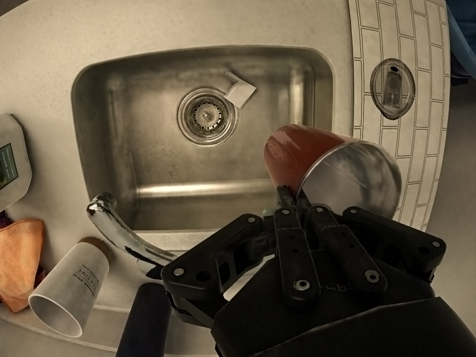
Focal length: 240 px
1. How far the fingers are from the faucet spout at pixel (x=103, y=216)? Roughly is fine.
0.16 meters
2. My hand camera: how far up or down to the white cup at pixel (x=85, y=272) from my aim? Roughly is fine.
0.16 meters down
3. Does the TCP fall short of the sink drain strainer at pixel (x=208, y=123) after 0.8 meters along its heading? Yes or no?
no
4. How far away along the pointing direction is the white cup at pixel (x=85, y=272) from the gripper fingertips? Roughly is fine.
0.06 meters
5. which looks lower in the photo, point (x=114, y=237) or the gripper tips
point (x=114, y=237)
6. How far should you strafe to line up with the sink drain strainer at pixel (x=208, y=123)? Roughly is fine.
0.10 meters to the left
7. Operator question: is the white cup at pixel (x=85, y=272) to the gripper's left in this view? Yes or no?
yes
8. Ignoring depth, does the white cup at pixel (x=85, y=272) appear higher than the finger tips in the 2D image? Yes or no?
no
